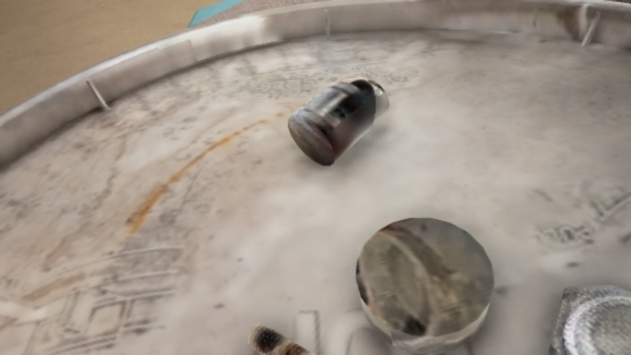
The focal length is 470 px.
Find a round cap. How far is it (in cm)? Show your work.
Position in the image: (450, 279)
Endpoints: (356, 286), (493, 286)
Size in the image = 493 - 356 = 137 px
Actual size: about 4.2 cm
Depth = focal length * actual size / size in the image = 470 * 4.2 / 137 = 14.4 cm
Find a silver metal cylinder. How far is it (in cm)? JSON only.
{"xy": [335, 129], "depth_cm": 20.7}
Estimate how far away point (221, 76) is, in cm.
30.2
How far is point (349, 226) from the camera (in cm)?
19.4
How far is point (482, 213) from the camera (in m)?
0.187
